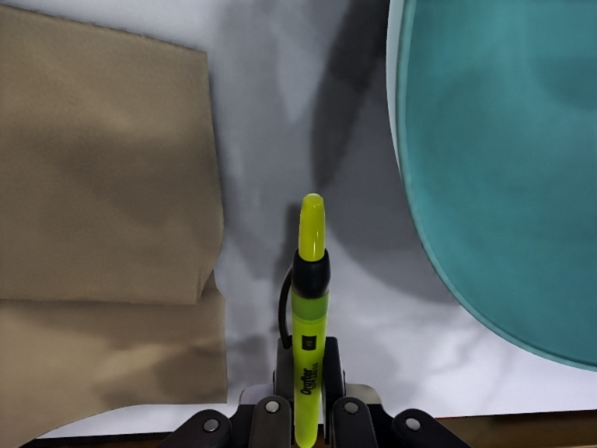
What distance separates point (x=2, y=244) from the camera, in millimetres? 134 mm.
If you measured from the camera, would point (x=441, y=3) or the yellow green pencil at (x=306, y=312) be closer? Point (x=441, y=3).
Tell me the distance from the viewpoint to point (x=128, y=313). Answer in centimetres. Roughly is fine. 17 cm.
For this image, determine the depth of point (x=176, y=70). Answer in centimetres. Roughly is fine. 11 cm.
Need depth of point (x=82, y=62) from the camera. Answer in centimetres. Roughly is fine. 10 cm.
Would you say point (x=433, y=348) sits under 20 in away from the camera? Yes.
